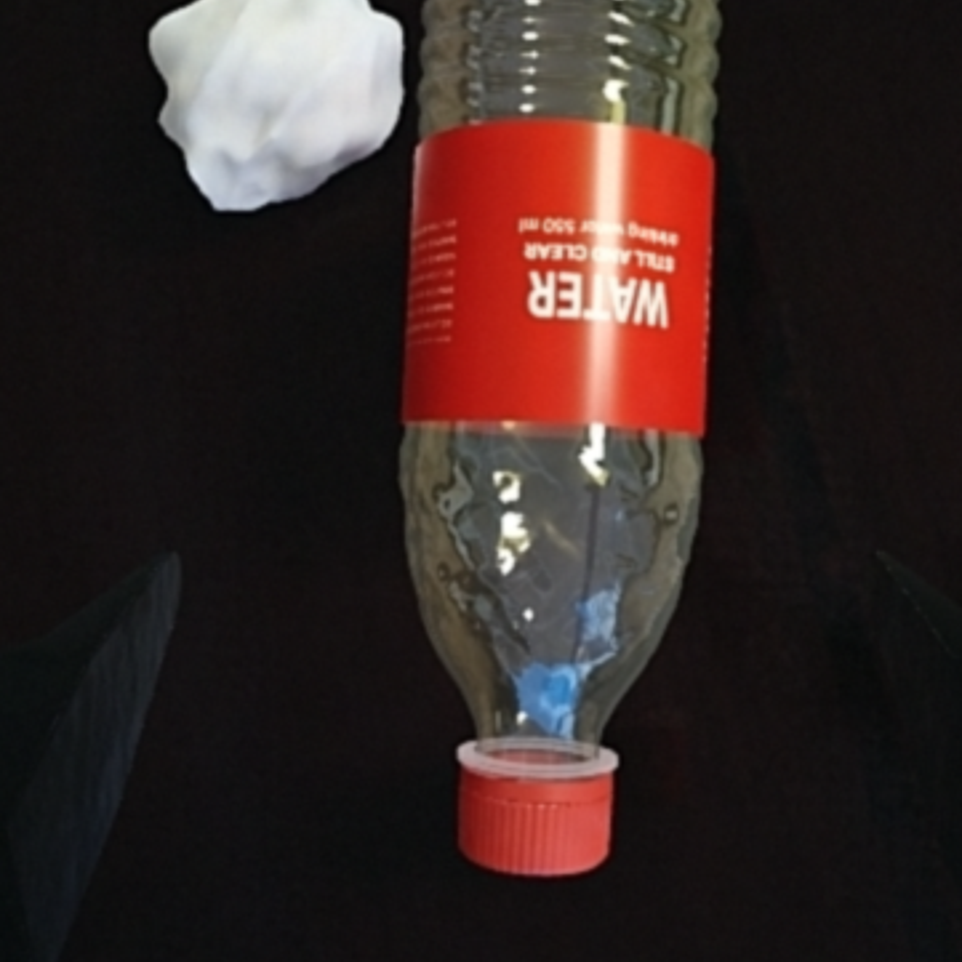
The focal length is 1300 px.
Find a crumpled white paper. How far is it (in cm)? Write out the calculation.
Position in the image: (321, 51)
Endpoints: (175, 141), (388, 16)
Size in pixels = sqrt((388 - 175)**2 + (141 - 16)**2) = 247 px
Real size ~ 5.7 cm
Depth = focal length * real size / size in pixels = 1300 * 5.7 / 247 = 30.0 cm
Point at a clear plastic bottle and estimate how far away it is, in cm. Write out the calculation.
Position in the image: (582, 382)
Endpoints: (407, 284), (708, 299)
Size in pixels = sqrt((708 - 407)**2 + (299 - 284)**2) = 301 px
Real size ~ 5.9 cm
Depth = focal length * real size / size in pixels = 1300 * 5.9 / 301 = 25.5 cm
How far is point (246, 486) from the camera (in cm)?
32.6
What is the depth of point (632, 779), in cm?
28.5
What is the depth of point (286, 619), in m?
0.319
